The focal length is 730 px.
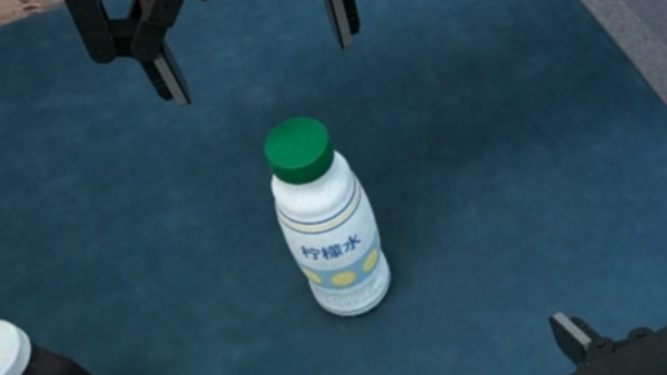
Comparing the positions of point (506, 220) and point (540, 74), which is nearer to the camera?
point (506, 220)

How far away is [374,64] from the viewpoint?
75.1cm

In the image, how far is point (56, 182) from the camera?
2.442ft

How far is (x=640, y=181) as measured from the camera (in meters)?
0.608

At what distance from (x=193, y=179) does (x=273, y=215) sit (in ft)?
0.315

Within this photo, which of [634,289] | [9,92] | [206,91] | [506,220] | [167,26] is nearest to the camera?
[167,26]

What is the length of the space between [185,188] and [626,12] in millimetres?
1400

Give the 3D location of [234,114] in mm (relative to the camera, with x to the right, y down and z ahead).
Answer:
(-98, -73, 750)

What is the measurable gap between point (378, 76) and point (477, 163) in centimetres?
15.0

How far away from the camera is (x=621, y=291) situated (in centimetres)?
55.6

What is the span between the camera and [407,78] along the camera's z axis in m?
0.731

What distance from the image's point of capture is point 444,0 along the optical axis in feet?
2.574

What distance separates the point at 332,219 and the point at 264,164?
23.4 centimetres

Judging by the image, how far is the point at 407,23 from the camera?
77.5 cm

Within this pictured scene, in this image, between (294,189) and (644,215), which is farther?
(644,215)

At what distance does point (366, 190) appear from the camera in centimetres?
66.2

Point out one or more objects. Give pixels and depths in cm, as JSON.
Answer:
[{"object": "white bottle", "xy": [339, 242], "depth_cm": 49.9}, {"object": "green cap", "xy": [294, 149], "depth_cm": 45.3}]

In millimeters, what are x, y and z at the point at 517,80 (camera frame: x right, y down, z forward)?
(178, -103, 700)
